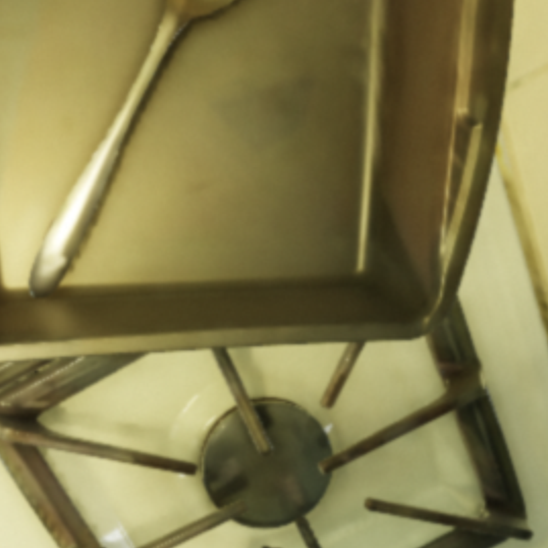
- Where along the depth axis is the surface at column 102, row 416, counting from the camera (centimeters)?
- 32.4 centimeters.
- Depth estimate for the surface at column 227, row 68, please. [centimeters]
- 27.2 centimeters.
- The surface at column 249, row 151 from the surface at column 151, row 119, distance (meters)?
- 0.045 meters.
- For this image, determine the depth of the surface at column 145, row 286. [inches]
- 10.6 inches.
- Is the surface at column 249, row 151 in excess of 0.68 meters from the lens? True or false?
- False.
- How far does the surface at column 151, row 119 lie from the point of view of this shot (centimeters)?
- 26.5 centimeters.
